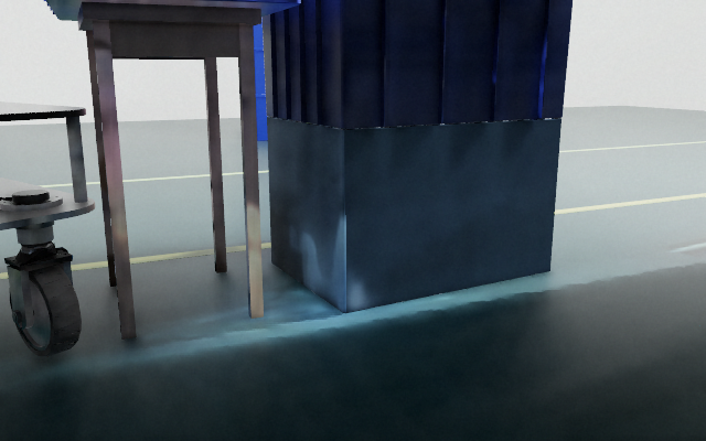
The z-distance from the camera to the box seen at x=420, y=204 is 1.2m.
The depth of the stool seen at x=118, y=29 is 1.0m.
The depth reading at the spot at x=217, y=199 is 1.4m.
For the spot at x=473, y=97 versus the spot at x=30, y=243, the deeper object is the spot at x=473, y=97.
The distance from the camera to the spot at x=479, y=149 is 1.3m.
